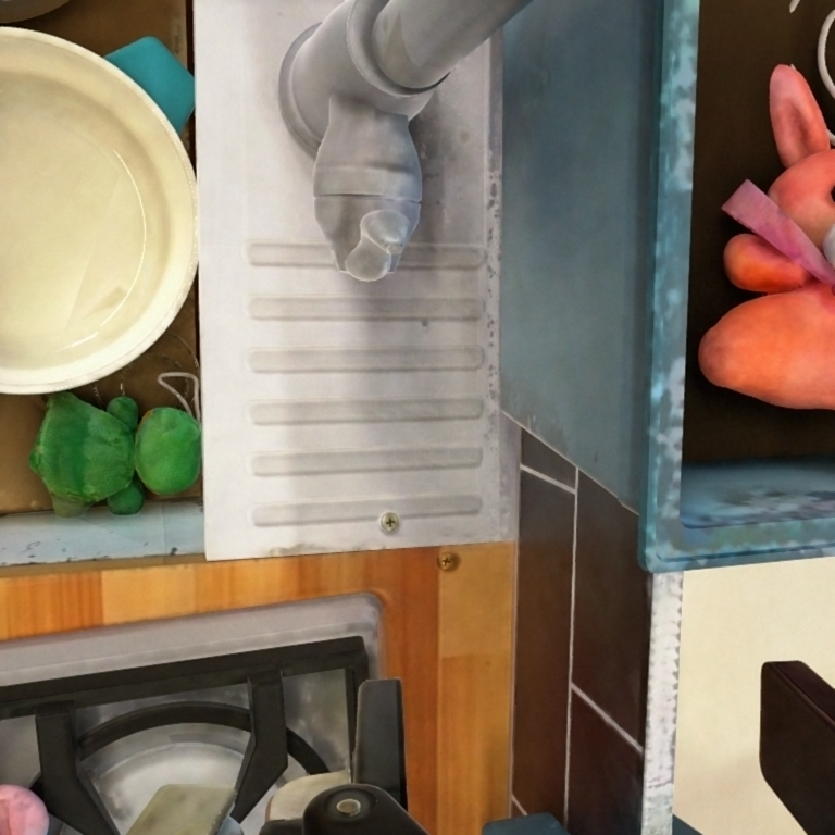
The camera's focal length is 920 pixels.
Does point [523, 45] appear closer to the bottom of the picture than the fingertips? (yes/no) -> No.
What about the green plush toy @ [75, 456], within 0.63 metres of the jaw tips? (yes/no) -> Yes.
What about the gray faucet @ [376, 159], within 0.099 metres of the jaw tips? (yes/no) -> No.
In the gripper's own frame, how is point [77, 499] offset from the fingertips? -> Left by 0.161 metres, down by 0.012 metres, forward by 0.216 metres.
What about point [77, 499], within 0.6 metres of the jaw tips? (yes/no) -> Yes.
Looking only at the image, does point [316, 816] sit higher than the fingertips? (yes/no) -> No.
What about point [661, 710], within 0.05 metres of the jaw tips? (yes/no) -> No.
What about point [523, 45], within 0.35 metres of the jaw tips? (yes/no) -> Yes.
